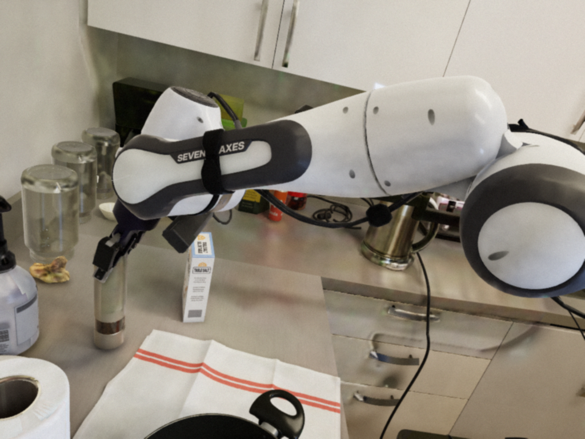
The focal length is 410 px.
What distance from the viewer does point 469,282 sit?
1336mm

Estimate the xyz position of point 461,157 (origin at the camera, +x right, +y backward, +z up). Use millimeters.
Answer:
(146, -353, 53)

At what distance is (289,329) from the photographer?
36.66 inches

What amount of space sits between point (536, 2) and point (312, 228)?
0.925m

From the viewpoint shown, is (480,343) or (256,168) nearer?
(256,168)

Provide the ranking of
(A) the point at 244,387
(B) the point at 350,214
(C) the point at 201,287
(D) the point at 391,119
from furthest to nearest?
1. (B) the point at 350,214
2. (C) the point at 201,287
3. (A) the point at 244,387
4. (D) the point at 391,119

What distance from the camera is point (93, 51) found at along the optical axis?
4.185 feet

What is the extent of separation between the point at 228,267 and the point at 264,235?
0.231m

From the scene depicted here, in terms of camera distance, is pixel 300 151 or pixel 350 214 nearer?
pixel 300 151

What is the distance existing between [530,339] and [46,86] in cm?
159.1

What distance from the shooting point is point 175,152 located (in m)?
0.438

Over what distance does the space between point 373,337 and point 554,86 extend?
3.094ft

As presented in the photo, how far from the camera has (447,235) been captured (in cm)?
158.9

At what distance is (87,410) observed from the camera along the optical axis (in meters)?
0.652

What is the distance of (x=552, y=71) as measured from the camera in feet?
3.994

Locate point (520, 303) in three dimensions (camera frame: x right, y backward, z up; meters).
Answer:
(0.712, -1.282, -0.263)

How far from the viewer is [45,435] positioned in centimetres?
33.8
